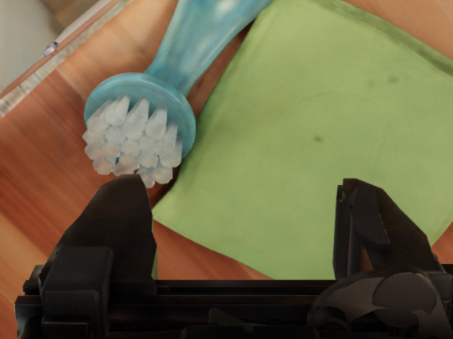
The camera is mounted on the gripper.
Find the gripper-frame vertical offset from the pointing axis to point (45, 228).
0.04 meters down.
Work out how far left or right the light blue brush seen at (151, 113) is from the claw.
0.03 meters left.
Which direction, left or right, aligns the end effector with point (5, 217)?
Left.
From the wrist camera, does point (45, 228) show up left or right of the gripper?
Left.
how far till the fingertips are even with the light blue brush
0.05 meters.
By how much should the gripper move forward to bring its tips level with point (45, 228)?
0.07 meters.
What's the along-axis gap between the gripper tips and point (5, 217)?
0.07 meters.
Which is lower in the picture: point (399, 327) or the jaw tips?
Point (399, 327).
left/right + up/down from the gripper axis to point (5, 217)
0.09 meters left, then 0.04 meters down.
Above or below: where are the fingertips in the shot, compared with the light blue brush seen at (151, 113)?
Below.
